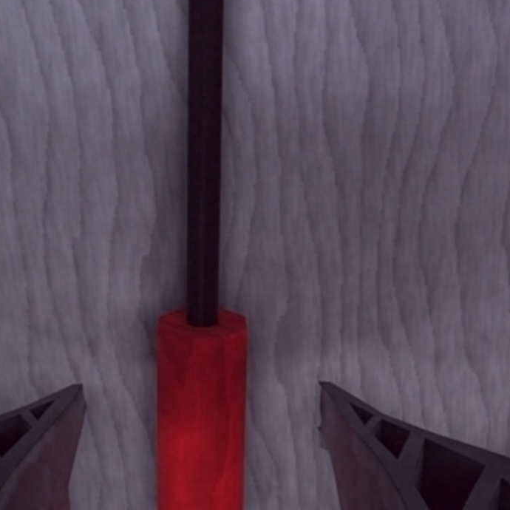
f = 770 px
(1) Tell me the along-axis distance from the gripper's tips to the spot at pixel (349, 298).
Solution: Still 1.0 centimeters.
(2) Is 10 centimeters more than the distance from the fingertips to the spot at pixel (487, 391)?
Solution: Yes.
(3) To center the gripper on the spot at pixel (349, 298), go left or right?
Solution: Pretty sure it's right.
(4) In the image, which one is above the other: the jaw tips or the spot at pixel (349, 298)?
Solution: In the image, the spot at pixel (349, 298) is above the jaw tips.
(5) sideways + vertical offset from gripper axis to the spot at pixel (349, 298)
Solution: You'd move 2.4 centimeters right and 1.9 centimeters up.
